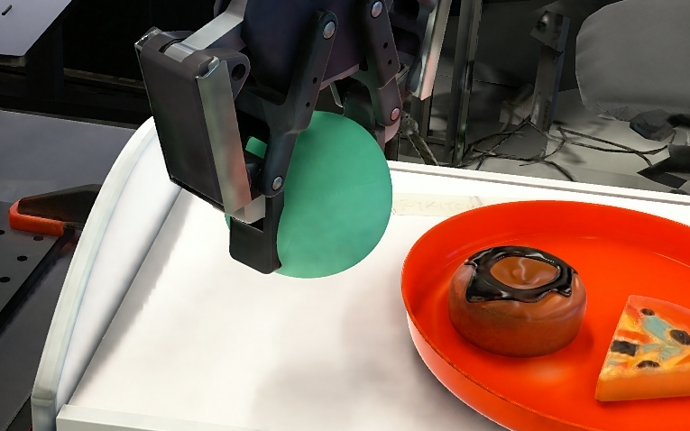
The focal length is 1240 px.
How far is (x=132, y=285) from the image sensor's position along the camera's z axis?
1.813ft

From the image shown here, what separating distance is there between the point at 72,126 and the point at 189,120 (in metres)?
0.57

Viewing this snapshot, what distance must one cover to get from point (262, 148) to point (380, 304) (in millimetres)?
124

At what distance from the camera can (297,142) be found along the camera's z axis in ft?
1.48

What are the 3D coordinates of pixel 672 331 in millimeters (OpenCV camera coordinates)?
(137, 48, 514)

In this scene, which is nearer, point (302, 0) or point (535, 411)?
point (302, 0)

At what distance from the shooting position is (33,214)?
2.557ft

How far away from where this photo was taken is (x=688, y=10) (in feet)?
6.93

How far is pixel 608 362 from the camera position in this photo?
1.628 feet

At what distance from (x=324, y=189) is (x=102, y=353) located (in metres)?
0.13

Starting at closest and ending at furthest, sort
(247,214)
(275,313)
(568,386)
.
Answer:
1. (247,214)
2. (568,386)
3. (275,313)

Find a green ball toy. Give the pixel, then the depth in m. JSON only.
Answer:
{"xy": [321, 219], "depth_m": 0.447}

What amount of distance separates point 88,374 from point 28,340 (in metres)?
0.21

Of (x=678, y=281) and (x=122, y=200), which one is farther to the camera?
(x=678, y=281)

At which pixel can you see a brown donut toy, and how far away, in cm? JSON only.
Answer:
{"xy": [495, 288], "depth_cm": 51.6}

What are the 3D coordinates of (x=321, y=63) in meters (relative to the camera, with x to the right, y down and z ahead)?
(-0.008, -0.052, 0.419)

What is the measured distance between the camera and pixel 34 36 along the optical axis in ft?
3.70

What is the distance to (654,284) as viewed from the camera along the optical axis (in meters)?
0.58

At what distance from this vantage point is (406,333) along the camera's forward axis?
0.54 metres
